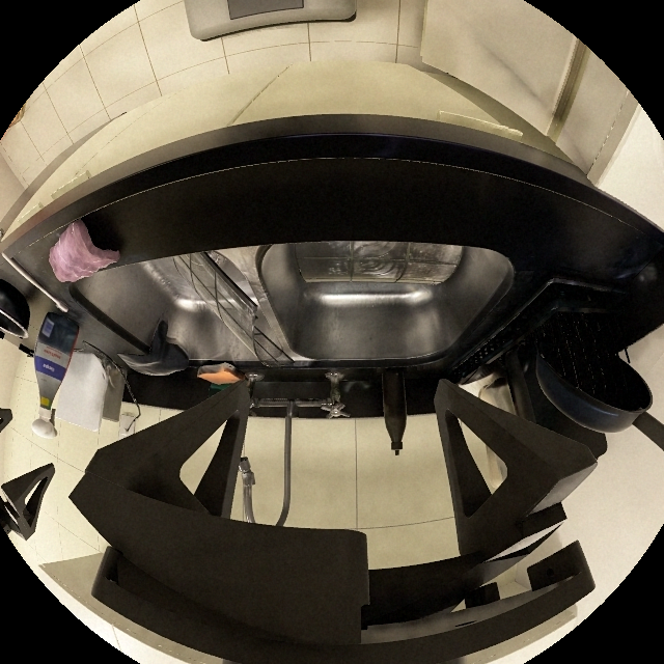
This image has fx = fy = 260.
- nearer to lens (the tap at column 253, row 377 / the spray bottle at column 59, row 336): spray bottle
- camera-to-dark cloth at column 162, row 361 distance (cm): 57
- the white flat panel at column 81, row 372 distance from lens (cm): 51
- the spot at column 414, row 211 camera depth (cm): 21
- dist the spray bottle at column 59, row 336 to the white flat panel at column 81, row 372 (cm): 26
- camera-nearest of the spot at column 323, row 72 and the spot at column 198, row 127: spot at column 198, row 127
- farther target (the spot at column 90, row 405, the black dish rack at column 557, row 309): spot at column 90, row 405
